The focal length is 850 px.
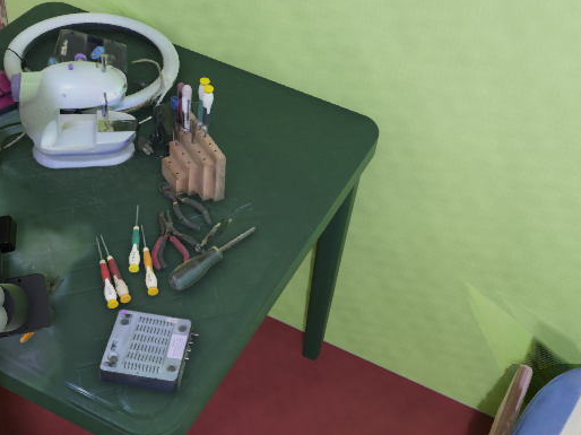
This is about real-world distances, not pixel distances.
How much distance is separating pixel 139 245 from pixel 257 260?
0.565ft

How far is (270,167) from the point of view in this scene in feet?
4.548

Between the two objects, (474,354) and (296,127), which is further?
(474,354)

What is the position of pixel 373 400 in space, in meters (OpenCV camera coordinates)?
(0.183, 0.403, 1.873)

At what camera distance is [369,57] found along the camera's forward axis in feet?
4.666

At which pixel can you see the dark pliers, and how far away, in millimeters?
[168,226], 1258 millimeters

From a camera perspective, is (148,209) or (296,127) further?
(296,127)

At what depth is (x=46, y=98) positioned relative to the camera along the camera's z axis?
4.093 ft

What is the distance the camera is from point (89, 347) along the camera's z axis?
3.652 feet

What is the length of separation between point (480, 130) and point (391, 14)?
24.6 centimetres

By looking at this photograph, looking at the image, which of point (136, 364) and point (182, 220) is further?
point (182, 220)

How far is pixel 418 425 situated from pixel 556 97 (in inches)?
32.99

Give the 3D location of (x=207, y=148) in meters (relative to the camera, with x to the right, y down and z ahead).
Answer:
(-0.124, -0.103, 1.276)

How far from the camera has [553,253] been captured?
1.506 metres

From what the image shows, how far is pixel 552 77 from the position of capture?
4.237 ft

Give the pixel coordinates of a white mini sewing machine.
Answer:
(52,136)

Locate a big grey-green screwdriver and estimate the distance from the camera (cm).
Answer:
(199,267), 119.0 cm

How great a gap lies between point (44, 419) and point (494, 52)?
45.73 inches

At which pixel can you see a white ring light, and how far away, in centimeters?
[16,45], 149.9 centimeters

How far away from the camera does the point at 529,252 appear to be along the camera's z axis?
5.018ft

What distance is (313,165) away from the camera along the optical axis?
139.9 centimetres
